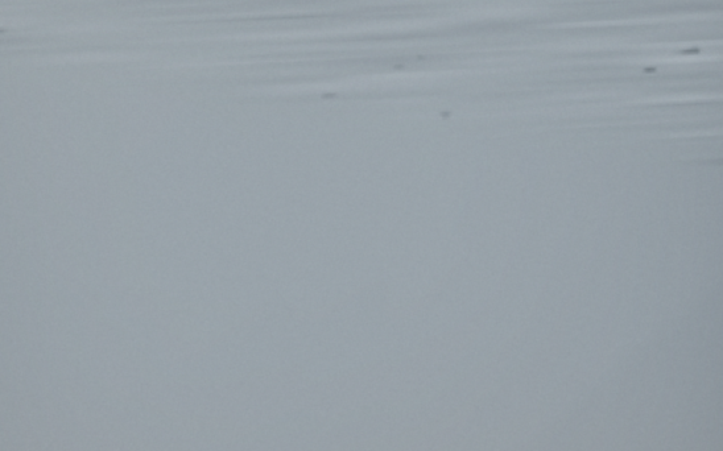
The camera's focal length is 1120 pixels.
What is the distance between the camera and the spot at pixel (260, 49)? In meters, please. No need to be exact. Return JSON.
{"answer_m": 0.32}

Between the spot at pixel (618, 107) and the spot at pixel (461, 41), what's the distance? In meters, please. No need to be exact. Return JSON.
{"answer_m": 0.05}

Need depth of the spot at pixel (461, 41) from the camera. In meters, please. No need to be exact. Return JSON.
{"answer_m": 0.32}

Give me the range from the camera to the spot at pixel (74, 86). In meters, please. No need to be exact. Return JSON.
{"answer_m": 0.31}

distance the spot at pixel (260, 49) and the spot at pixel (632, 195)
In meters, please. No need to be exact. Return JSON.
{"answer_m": 0.12}

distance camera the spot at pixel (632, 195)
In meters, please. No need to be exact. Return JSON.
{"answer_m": 0.34}

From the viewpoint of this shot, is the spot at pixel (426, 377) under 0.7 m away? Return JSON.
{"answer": true}

